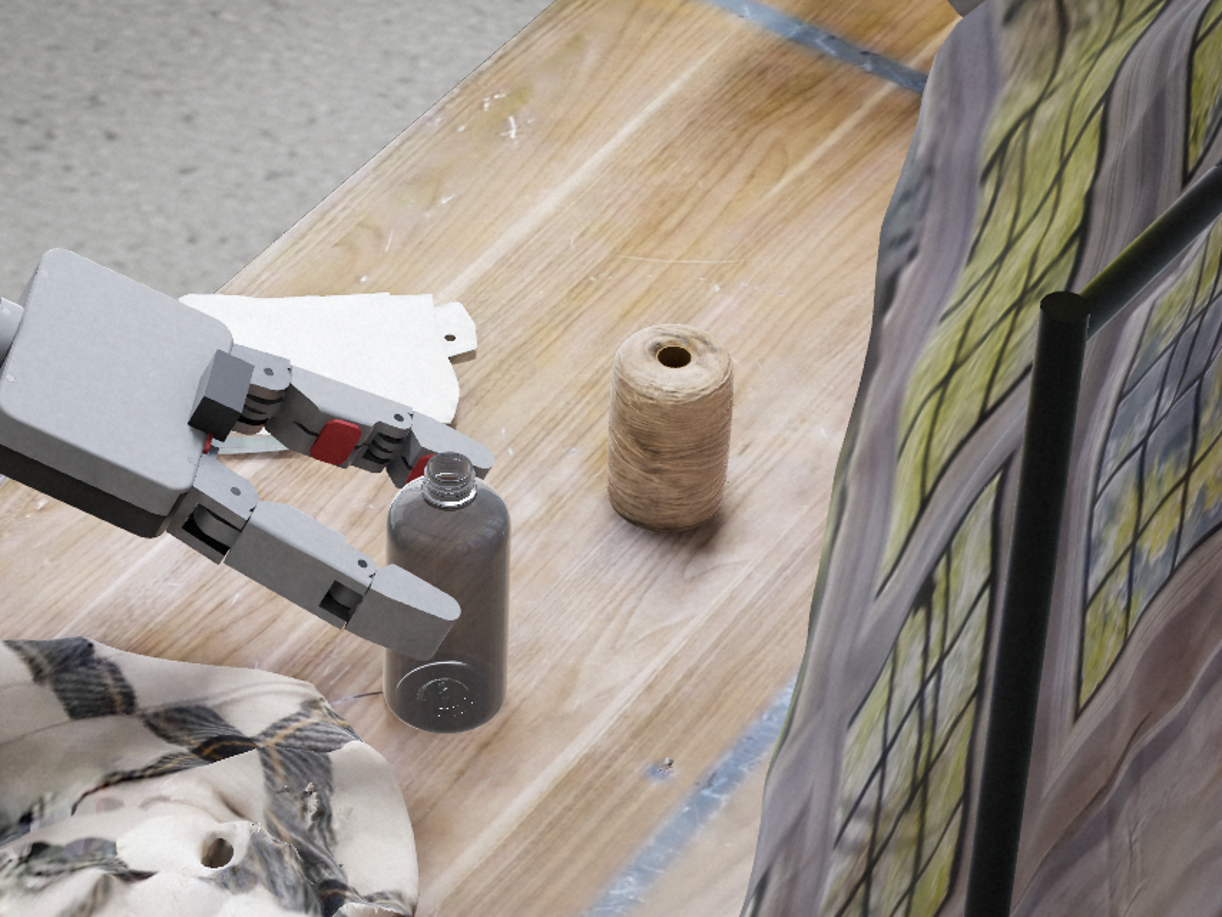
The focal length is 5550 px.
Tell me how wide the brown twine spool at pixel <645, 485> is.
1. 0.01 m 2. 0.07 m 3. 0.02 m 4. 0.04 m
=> 2.
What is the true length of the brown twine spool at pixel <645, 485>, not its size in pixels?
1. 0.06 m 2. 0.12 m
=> 2.
